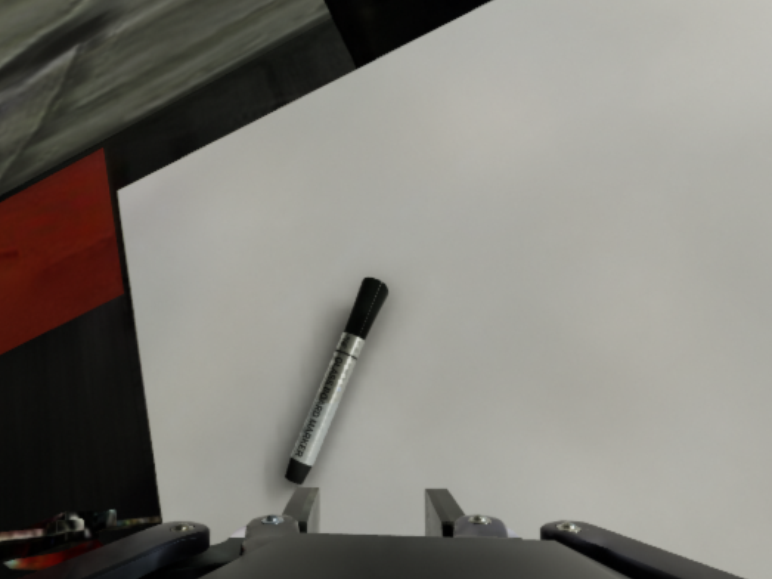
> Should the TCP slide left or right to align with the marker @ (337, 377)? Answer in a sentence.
With respect to the fingers, the marker @ (337, 377) is located on the left.
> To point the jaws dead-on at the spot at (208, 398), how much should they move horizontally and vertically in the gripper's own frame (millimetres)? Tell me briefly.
You'd move 113 mm to the left and 30 mm up.
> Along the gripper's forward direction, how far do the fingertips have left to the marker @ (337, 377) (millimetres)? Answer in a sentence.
The marker @ (337, 377) lies ahead of the gripper tips, along the gripper axis, by 142 mm.
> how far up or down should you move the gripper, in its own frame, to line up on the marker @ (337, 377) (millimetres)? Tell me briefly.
It's 45 mm up in the gripper's frame.
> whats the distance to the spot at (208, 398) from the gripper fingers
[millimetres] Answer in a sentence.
Distance from the claw tips to the spot at (208, 398) is estimated at 218 mm.
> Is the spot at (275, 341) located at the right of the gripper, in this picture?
No.
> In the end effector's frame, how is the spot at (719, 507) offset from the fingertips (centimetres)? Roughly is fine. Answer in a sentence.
It's 18 cm to the right, 2 cm down and 9 cm forward in the gripper's frame.
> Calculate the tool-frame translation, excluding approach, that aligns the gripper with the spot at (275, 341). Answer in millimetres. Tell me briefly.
Shift 66 mm to the left and 70 mm up.
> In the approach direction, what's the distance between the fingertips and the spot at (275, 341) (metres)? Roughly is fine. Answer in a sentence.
For the fingertips to be even with the spot at (275, 341), the arm must advance 0.18 m.
